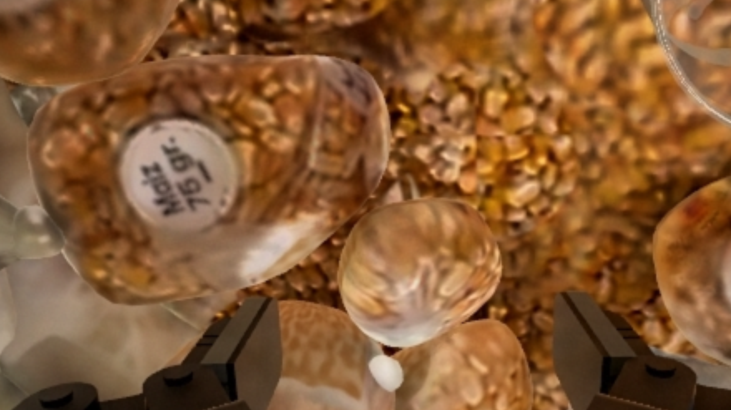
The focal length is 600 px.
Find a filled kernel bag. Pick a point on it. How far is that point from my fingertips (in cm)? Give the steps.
Where the fingertips would meet: at (417, 328), depth ≈ 15.4 cm
Filled kernel bag: at (432, 269), depth ≈ 18.5 cm
Forward = object depth - fingertip depth = 18.5 - 15.4 = 3.1 cm
Right of the fingertips ≈ 0.5 cm
Down from the fingertips ≈ -1.2 cm
Distance = sqrt(forward^2 + right^2 + down^2) = sqrt(3.1^2 + 0.5^2 + (-1.2)^2) = 3.4 cm
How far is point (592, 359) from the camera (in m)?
0.121
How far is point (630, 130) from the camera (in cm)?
20.2
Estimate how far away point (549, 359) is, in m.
0.239
